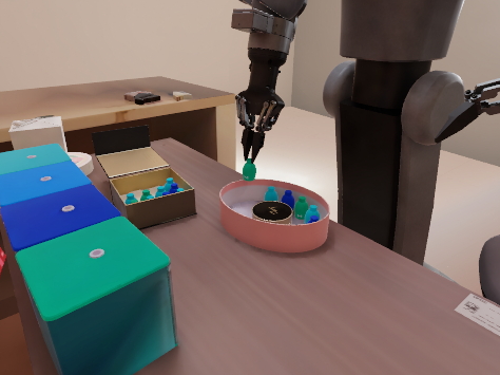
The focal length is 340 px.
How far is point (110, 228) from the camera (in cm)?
40.2
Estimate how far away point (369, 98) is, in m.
0.724
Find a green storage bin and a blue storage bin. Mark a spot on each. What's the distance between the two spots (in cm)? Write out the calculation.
Green storage bin: at (75, 275), depth ≈ 32.8 cm
Blue storage bin: at (52, 212), depth ≈ 43.6 cm
Difference across the image ≈ 9.4 cm
Depth difference = 43.6 − 32.8 = 10.8 cm
Straight-line distance = √(difference across the image² + depth difference²) = √(9.4² + 10.8²) = 14.3 cm
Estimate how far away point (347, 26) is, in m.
0.690
